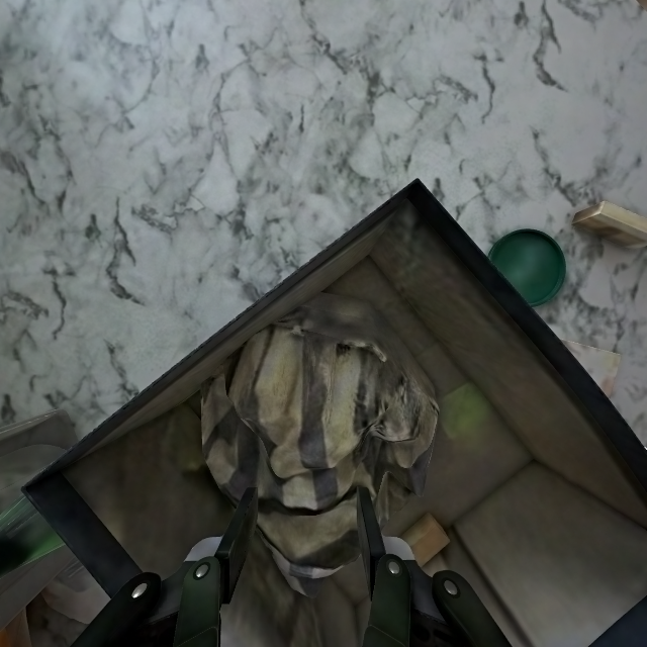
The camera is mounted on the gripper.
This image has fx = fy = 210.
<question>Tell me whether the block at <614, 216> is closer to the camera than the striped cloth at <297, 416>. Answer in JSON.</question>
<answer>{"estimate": false}</answer>
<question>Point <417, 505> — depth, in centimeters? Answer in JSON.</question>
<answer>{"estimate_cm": 23.2}</answer>
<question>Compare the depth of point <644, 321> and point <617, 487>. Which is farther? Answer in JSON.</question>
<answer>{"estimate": "point <644, 321>"}</answer>
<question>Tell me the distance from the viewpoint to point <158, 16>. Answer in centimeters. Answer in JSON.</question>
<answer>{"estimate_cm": 22.8}</answer>
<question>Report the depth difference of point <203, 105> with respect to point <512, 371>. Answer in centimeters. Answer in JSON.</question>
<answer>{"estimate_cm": 6.4}</answer>
